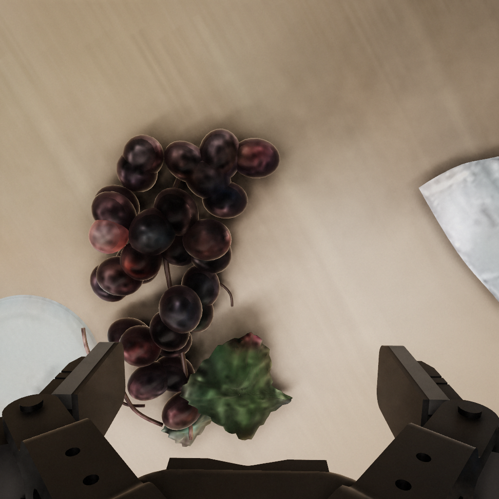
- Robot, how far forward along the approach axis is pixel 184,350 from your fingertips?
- Approximately 6.5 cm.
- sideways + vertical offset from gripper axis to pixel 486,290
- 12.4 cm to the right and 0.4 cm up should do it.
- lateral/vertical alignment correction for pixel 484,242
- Just 11.5 cm to the right and 3.1 cm up.
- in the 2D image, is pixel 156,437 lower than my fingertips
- Yes.
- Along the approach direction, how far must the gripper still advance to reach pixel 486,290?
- Close to 8.1 cm.
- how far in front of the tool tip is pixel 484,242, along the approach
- Estimated 7.1 cm.
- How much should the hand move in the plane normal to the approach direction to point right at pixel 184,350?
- The in-plane displacement from the gripper axis to pixel 184,350 amounts to 3.4 cm to the left and 2.4 cm down.
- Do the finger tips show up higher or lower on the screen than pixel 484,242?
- The finger tips are lower in the photo.
